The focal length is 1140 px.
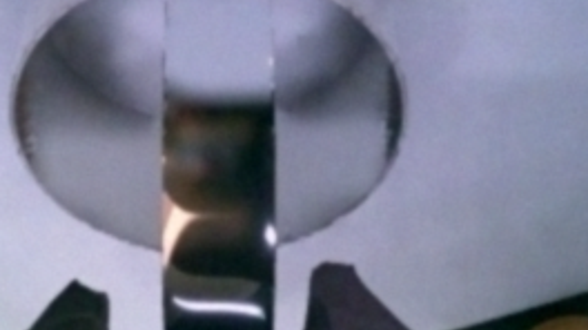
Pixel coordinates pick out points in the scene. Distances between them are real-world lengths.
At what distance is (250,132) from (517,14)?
0.087 meters

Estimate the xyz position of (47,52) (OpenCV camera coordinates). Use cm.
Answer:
(-4.6, -2.1, 20.8)

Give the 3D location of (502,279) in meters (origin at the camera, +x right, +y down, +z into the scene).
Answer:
(0.048, 0.027, 0.270)

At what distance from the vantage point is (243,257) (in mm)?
145

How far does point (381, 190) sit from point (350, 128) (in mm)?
41

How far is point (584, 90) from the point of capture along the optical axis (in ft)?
0.753

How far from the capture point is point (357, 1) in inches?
6.73

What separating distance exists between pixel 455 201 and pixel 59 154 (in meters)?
0.093

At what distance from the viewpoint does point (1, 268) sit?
0.850ft

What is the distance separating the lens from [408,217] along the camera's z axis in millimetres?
253

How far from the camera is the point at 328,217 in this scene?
201 millimetres

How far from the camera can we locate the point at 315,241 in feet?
0.845

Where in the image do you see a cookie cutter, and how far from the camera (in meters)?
(221, 239), 0.144 meters

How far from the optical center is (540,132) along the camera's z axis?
0.237 m
